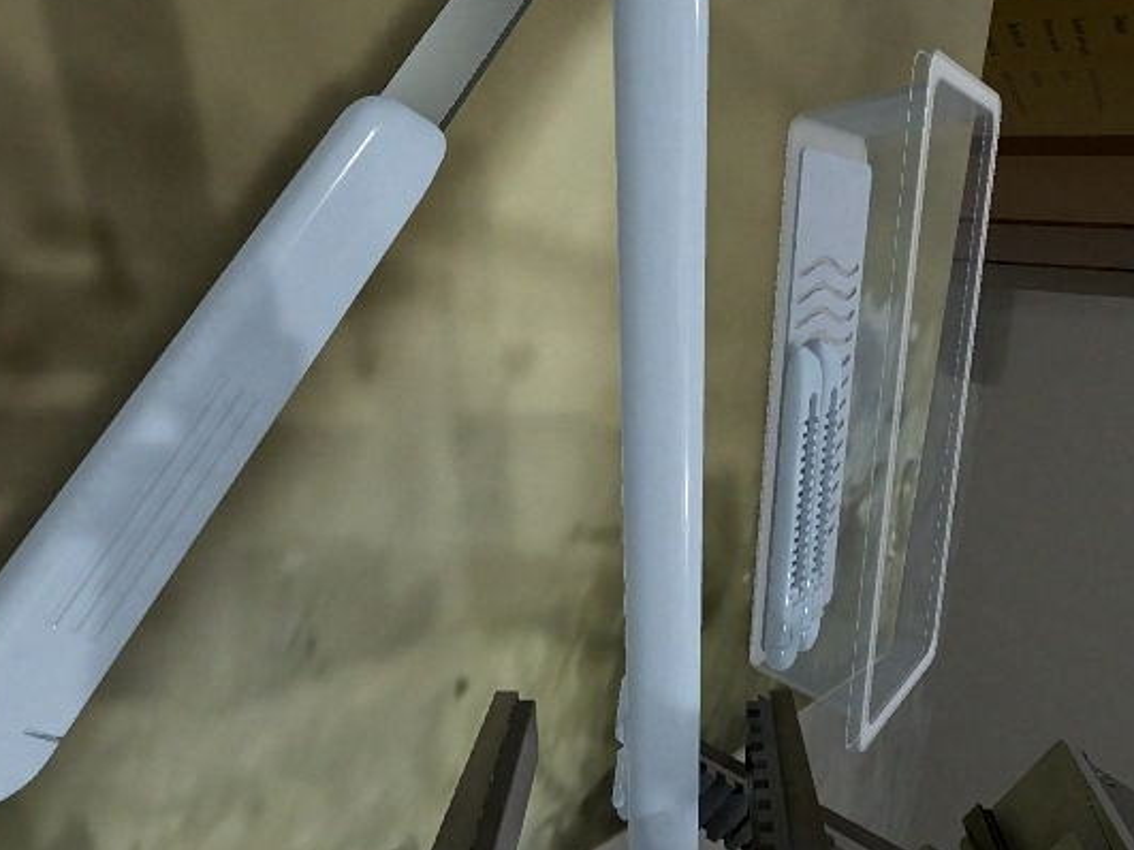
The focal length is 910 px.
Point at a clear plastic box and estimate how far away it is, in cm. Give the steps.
Location: (900, 293)
Endpoints: (826, 704), (898, 87)
Size in the image = √((898 - 826)² + (704 - 87)²) = 621 px
Real size ≈ 26.2 cm
Distance from the camera = focal length · real size / size in the image = 910 · 26.2 / 621 = 38.4 cm
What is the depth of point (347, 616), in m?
0.219
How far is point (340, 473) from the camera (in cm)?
21.1
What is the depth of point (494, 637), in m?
0.269
